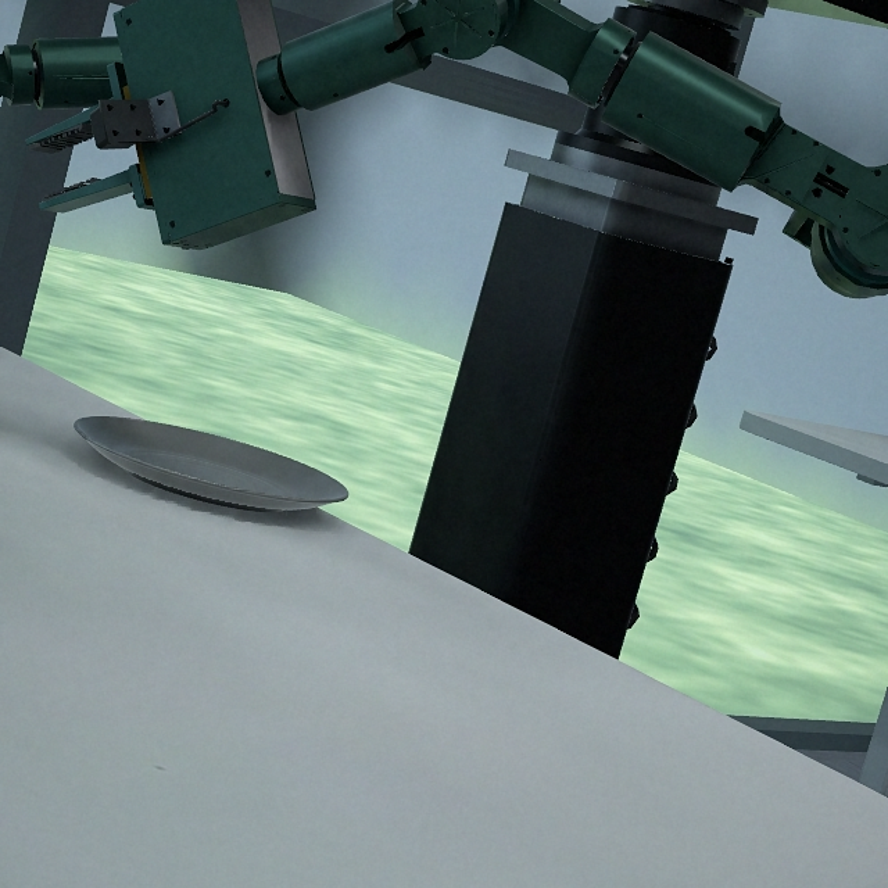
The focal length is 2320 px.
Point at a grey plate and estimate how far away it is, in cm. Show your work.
Position in the image: (211, 473)
Edge pixels: (82, 436), (341, 501)
Size in pixels = √((341 − 82)² + (501 − 436)²) = 267 px
Real size ≈ 16.8 cm
Distance = focal length × real size / size in pixels = 2320 × 16.8 / 267 = 146.0 cm
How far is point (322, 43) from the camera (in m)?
1.358
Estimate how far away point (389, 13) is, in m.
1.338
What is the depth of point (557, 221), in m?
1.760
